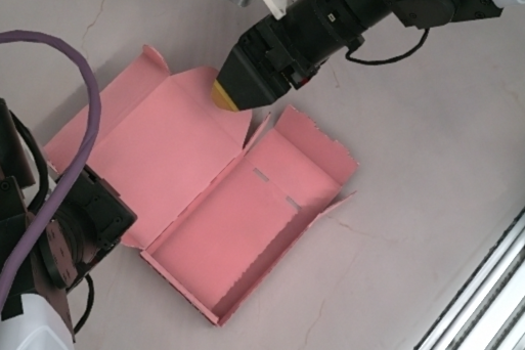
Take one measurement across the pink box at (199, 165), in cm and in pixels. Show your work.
Actual span ~ 24.6 cm
Endpoints: (108, 84), (291, 247)
Apparent span = sqrt((291 - 108)**2 + (247 - 84)**2) = 245 px
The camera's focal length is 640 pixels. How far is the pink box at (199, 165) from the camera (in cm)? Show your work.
Distance from the camera = focal length * actual span / apparent span = 640 * 24.6 / 245 = 64.3 cm
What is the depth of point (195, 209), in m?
0.67
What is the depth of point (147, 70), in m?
0.64
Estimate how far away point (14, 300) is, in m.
0.29
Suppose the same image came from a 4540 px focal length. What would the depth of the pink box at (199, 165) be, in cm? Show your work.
Distance from the camera = focal length * actual span / apparent span = 4540 * 24.6 / 245 = 455.9 cm
